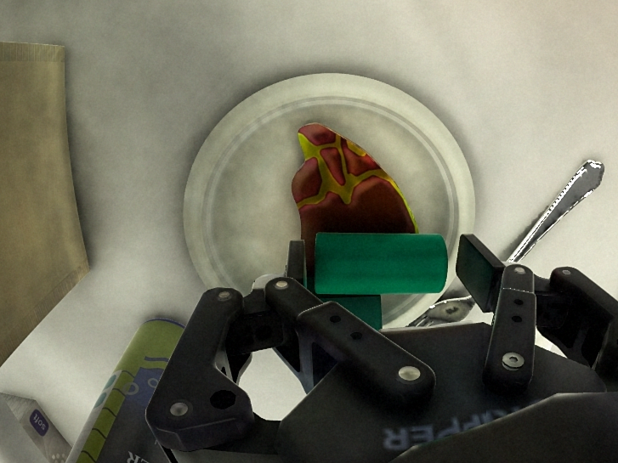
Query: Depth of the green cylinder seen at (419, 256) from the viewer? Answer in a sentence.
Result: Relative to the camera, the green cylinder seen at (419, 256) sits at a depth of 15.6 centimeters.
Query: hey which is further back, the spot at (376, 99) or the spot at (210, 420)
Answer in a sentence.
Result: When the spot at (376, 99) and the spot at (210, 420) are compared by camera distance, the farther is the spot at (376, 99).
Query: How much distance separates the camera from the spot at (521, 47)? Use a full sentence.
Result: The distance from the camera to the spot at (521, 47) comes out to 15.7 centimeters.
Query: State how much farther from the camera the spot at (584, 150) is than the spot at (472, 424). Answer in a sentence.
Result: Along the viewing axis, the spot at (584, 150) lies beyond the spot at (472, 424) by 11.5 centimeters.
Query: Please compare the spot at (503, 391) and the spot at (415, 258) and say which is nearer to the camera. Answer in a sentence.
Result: In the depth comparison of the spot at (503, 391) and the spot at (415, 258), the closer one is the spot at (503, 391).
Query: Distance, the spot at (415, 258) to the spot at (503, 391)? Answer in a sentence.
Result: As the crow flies, the spot at (415, 258) to the spot at (503, 391) is 9.1 centimeters.
